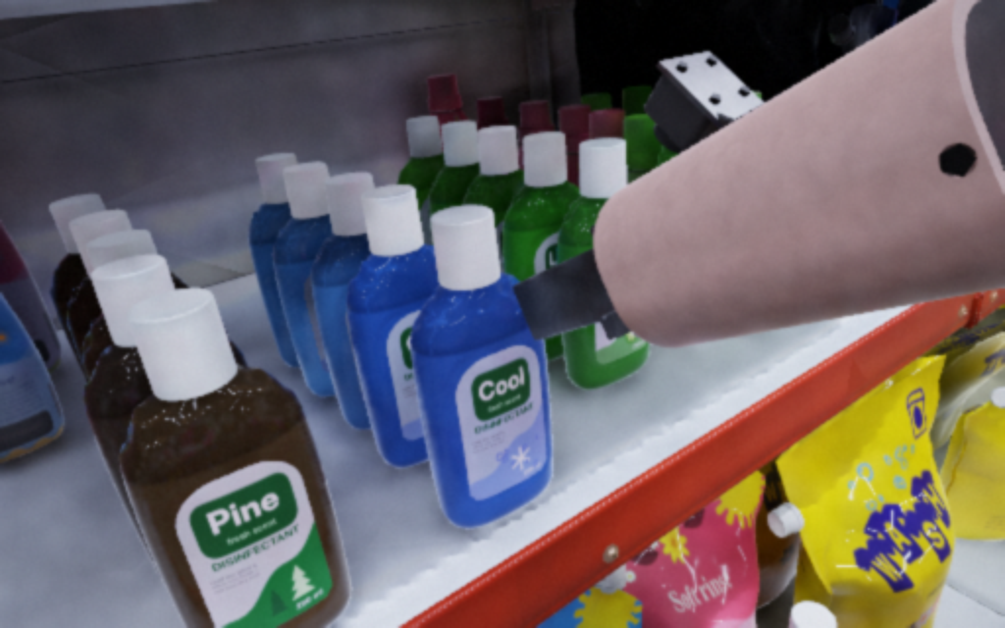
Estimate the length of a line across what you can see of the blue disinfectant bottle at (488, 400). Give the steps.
True size ≈ 7.1 cm
Edge pixels: (420, 413), (549, 389)
Size in the image = √((549 − 420)² + (413 − 389)²) = 131 px
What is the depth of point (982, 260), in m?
0.109
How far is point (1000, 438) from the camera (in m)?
0.662
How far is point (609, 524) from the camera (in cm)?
35.6
